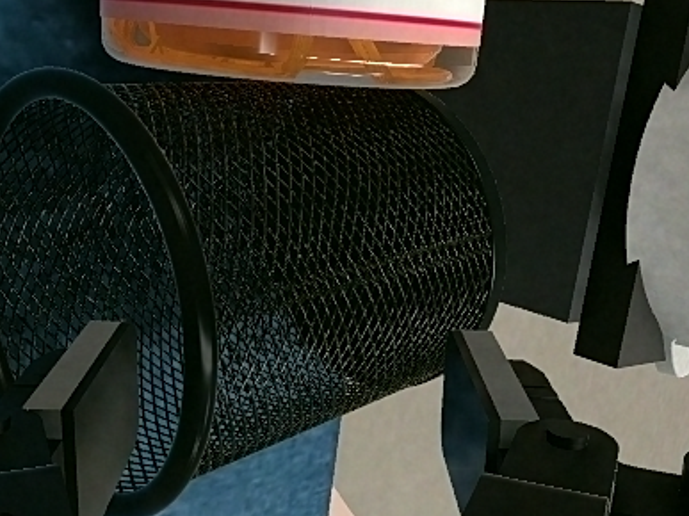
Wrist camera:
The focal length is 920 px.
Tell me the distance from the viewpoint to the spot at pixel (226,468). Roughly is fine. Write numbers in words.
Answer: eleven inches
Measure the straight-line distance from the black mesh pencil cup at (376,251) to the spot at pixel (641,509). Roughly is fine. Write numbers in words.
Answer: six inches
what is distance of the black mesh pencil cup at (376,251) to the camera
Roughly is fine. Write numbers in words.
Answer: ten inches
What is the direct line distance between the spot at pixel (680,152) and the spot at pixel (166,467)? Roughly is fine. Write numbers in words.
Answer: eleven inches
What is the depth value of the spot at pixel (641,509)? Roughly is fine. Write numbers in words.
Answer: four inches
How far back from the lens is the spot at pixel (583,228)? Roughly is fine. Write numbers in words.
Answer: sixteen inches
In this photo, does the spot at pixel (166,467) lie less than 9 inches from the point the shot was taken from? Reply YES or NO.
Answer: YES
